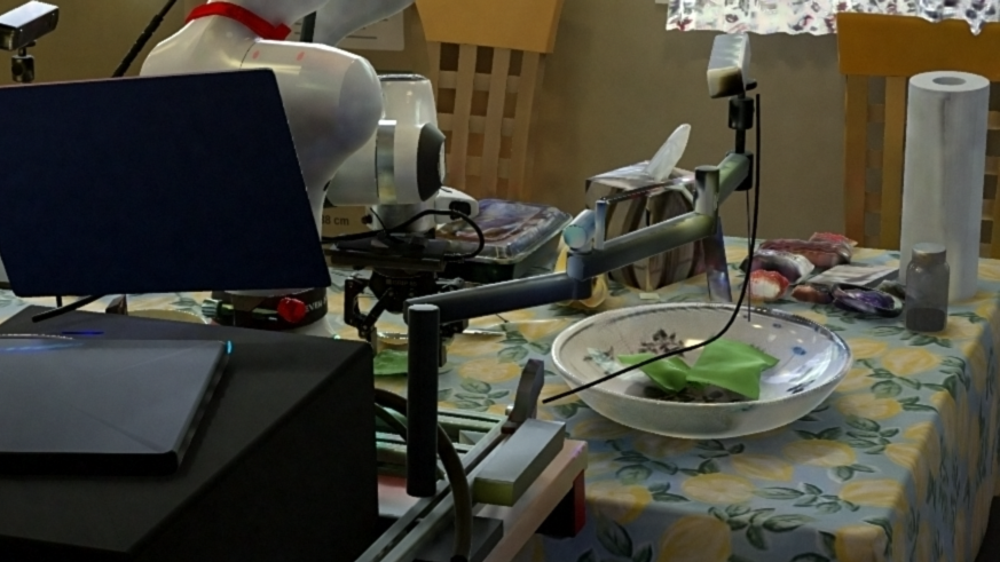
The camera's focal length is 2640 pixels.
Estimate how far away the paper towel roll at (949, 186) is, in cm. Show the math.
Actual size ≈ 9.7 cm
Endpoints: (904, 184), (982, 188)
Apparent size = sqrt((982 - 904)^2 + (188 - 184)^2) = 78 px
Depth = focal length * actual size / apparent size = 2640 * 9.7 / 78 = 328.3 cm
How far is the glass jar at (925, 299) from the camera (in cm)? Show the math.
Actual size ≈ 8.5 cm
Endpoints: (924, 333), (928, 265)
Apparent size = sqrt((928 - 924)^2 + (333 - 265)^2) = 68 px
Depth = focal length * actual size / apparent size = 2640 * 8.5 / 68 = 330.0 cm
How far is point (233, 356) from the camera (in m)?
2.427
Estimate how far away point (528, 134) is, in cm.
414.0
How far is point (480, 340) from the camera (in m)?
3.247
